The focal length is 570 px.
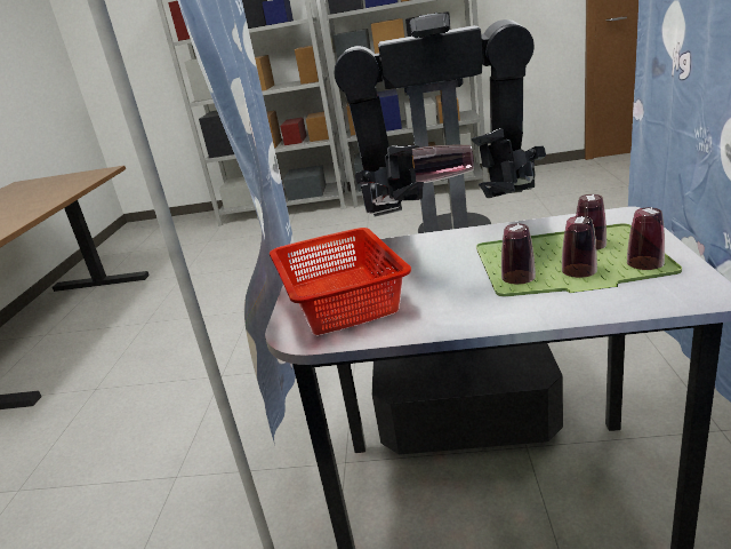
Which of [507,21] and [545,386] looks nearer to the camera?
[507,21]

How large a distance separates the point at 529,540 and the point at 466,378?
1.647 ft

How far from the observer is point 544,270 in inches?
52.89

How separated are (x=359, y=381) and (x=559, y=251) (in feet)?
3.751

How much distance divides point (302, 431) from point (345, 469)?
274mm

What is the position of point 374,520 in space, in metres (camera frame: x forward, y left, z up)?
(1.677, -0.025, -0.729)

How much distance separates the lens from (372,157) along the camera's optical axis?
1.616 meters

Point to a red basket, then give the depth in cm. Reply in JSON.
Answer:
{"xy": [372, 277], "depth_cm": 143.1}

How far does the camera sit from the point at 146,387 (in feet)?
8.269

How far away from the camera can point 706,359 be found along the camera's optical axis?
1.180m

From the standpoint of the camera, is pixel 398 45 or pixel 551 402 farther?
pixel 551 402

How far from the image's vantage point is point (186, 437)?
2158 millimetres

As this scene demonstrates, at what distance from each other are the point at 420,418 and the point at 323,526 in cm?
43.7

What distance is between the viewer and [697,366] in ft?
3.917

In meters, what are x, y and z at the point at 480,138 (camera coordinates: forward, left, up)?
(1.254, -0.253, 0.299)

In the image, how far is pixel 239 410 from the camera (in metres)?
2.266

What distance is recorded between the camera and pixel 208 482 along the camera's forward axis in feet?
6.312

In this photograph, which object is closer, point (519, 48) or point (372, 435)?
point (519, 48)

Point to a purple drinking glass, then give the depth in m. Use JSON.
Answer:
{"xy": [643, 253], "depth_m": 1.250}
